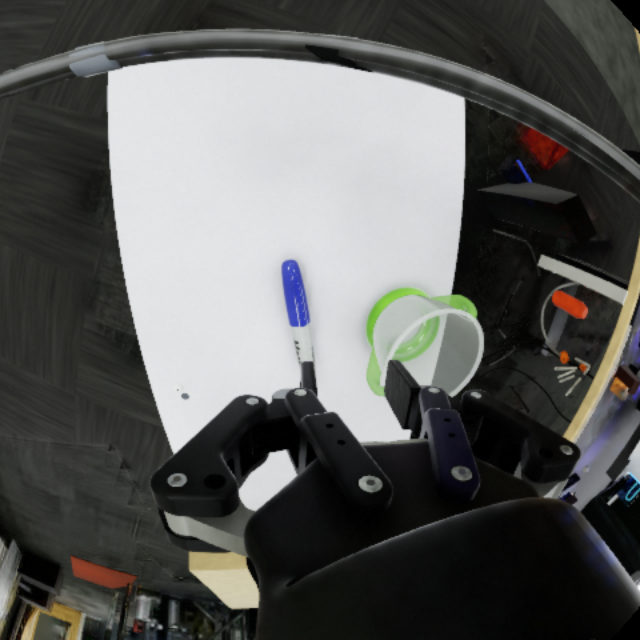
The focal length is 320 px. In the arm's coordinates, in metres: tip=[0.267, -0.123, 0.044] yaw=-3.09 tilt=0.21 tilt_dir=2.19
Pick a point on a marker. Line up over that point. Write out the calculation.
Marker: at (304, 338)
Where the gripper would land: (314, 301)
Offset right in the image: about -0.010 m
Offset up in the image: about -0.025 m
Image right, in the arm's axes = (cos(yaw), sin(yaw)) = (cos(-3.09), sin(-3.09)) = (-0.999, -0.052)
Image up, in the arm's axes = (-sin(yaw), cos(yaw)) = (0.052, -0.999)
Move = offset right * image right + offset up * image up = -0.010 * (-0.999, -0.052) + (-0.025) * (0.052, -0.999) = (0.009, 0.025) m
Target = tip + move = (0.267, -0.123) + (0.009, 0.025) = (0.276, -0.098) m
Distance to move = sqrt(0.009^2 + 0.025^2) = 0.027 m
Lined up before moving (within 0.02 m)? 0.027 >= 0.02, so no
